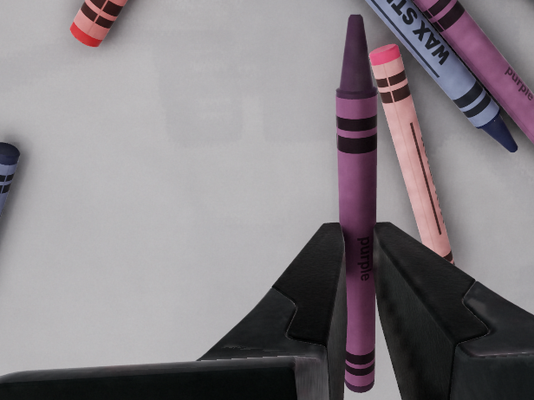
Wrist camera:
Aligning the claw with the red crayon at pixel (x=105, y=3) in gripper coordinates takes 2.5 inches left and 2.0 inches up.
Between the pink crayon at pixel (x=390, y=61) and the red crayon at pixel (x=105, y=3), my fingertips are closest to the pink crayon.
